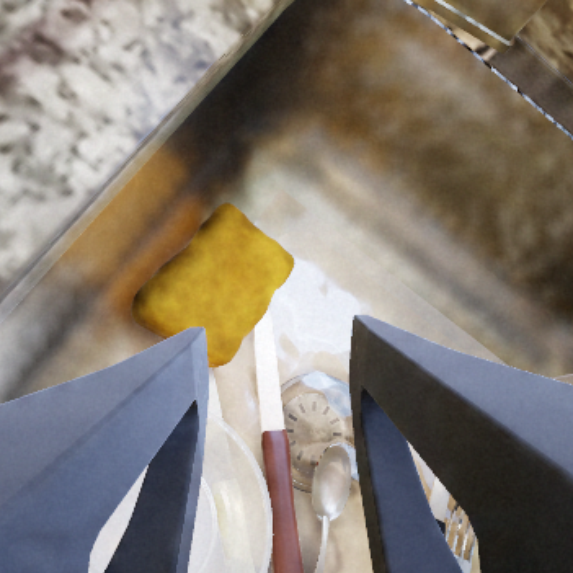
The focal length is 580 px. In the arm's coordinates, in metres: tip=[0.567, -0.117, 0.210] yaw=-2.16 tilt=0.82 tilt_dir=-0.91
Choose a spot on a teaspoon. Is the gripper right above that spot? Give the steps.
Teaspoon: pixel (327, 518)
Where the gripper would land: (148, 427)
Error right in the image ~ 0.103 m
Error up in the image ~ -0.048 m
Image right, in the arm's axes = (cos(yaw), sin(yaw)) = (cos(-2.16), sin(-2.16)) = (-0.556, -0.831)
Image up, in the arm's axes = (-sin(yaw), cos(yaw)) = (0.831, -0.556)
Move = error right * image right + error up * image up = 0.103 * (-0.556, -0.831) + (-0.048) * (0.831, -0.556) = (-0.097, -0.059) m
Goal = tip + move = (0.567, -0.117) + (-0.097, -0.059) = (0.470, -0.176) m
Distance to move = sqrt((-0.097)**2 + (-0.059)**2) = 0.114 m
Lined up (within 0.02 m)? 0.114 >= 0.02, so no
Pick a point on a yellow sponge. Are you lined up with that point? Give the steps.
Yellow sponge: pixel (237, 296)
Where the gripper would land: (148, 427)
Error right in the image ~ 0.042 m
Error up in the image ~ 0.070 m
Image right, in the arm's axes = (cos(yaw), sin(yaw)) = (cos(-2.16), sin(-2.16)) = (-0.556, -0.831)
Image up, in the arm's axes = (-sin(yaw), cos(yaw)) = (0.831, -0.556)
Move = error right * image right + error up * image up = 0.042 * (-0.556, -0.831) + 0.070 * (0.831, -0.556) = (0.035, -0.074) m
Goal = tip + move = (0.567, -0.117) + (0.035, -0.074) = (0.602, -0.191) m
Distance to move = sqrt(0.035**2 + (-0.074)**2) = 0.082 m
Lined up (within 0.02 m)? 0.082 >= 0.02, so no
